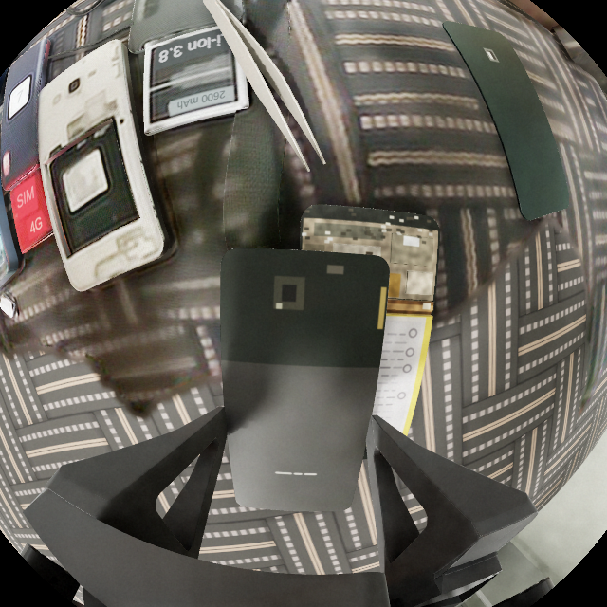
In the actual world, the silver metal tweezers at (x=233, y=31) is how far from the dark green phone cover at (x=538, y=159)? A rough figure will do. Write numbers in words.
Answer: nineteen centimetres
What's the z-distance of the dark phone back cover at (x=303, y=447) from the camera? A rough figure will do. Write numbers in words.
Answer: eleven centimetres
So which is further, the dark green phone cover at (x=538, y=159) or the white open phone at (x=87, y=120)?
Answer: the dark green phone cover
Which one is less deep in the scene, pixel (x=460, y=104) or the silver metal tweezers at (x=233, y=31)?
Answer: the silver metal tweezers at (x=233, y=31)
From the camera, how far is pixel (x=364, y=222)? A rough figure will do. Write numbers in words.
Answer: eleven centimetres
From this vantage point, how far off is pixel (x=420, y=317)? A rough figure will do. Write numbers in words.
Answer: twelve centimetres
